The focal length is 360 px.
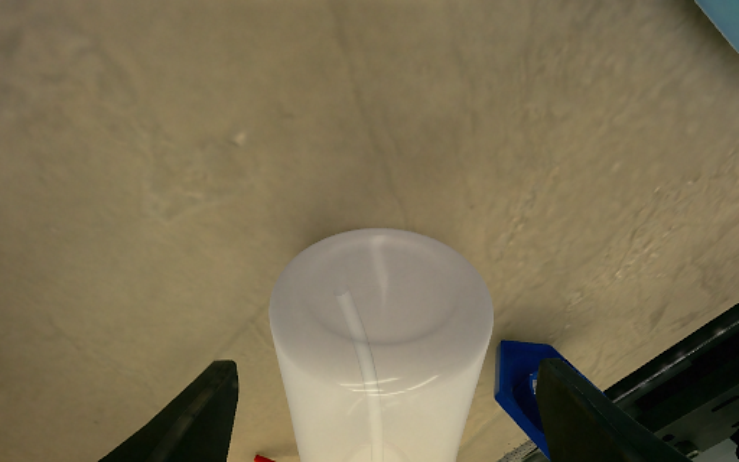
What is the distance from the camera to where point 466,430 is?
20.8cm

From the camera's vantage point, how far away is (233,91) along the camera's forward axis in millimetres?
88

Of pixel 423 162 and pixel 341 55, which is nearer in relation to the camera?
pixel 341 55

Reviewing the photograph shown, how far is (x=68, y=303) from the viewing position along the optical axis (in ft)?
0.368

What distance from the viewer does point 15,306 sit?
109 millimetres

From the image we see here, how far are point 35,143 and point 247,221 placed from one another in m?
0.052

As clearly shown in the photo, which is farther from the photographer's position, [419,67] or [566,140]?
[566,140]

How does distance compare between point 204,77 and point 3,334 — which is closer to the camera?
point 204,77

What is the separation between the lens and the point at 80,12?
0.075 meters

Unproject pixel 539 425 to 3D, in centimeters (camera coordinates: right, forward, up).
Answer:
(6.9, 14.6, -7.9)

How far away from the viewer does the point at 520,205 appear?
125 mm

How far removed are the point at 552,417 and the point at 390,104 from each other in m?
0.090

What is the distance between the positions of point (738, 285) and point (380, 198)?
7.68 inches

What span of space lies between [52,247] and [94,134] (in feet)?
0.126

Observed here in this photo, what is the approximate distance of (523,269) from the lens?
0.143 metres

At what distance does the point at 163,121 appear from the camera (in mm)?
89

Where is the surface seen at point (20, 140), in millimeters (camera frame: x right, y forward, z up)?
(-83, 85, 22)
